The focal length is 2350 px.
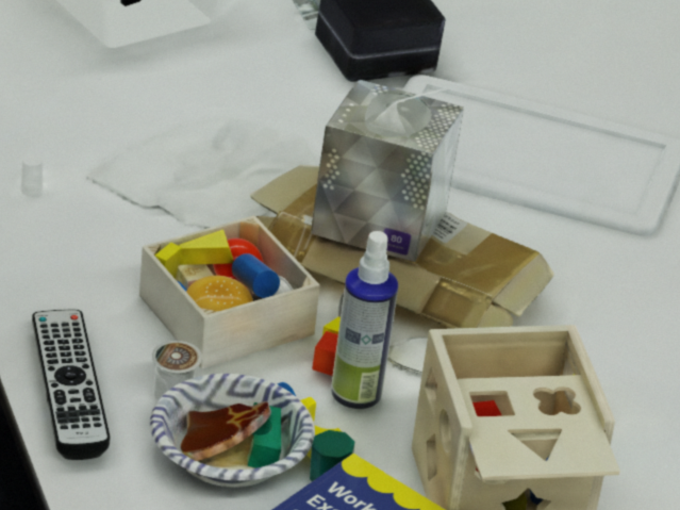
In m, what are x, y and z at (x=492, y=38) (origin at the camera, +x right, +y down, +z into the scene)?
(0.186, -0.264, 2.874)

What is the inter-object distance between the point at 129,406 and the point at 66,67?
2.023 feet

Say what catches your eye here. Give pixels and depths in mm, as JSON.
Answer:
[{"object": "spray bottle", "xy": [362, 377], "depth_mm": 2242}, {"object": "wooden shape sorter cube", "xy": [580, 460], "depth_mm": 2034}, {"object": "white plastic lid", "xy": [492, 149], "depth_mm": 2659}, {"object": "tissue box", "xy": [410, 166], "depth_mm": 2322}]

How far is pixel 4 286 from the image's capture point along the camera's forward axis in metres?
2.371

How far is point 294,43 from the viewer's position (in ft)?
9.251

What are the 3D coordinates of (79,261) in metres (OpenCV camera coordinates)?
(-0.268, 0.007, 2.419)

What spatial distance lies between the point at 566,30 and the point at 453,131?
1.888 feet

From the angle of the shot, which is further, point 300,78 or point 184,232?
point 300,78

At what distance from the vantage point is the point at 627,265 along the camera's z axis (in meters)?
2.508

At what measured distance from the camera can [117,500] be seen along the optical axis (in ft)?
6.981

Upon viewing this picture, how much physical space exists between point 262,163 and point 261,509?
1.849 ft

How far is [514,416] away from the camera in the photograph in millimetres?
2074

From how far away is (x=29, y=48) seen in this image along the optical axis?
9.025ft

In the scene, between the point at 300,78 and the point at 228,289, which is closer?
the point at 228,289

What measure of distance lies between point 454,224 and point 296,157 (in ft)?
0.801

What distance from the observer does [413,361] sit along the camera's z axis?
232.9 cm

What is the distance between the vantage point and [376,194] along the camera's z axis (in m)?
2.350

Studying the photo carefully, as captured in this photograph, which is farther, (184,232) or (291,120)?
(291,120)
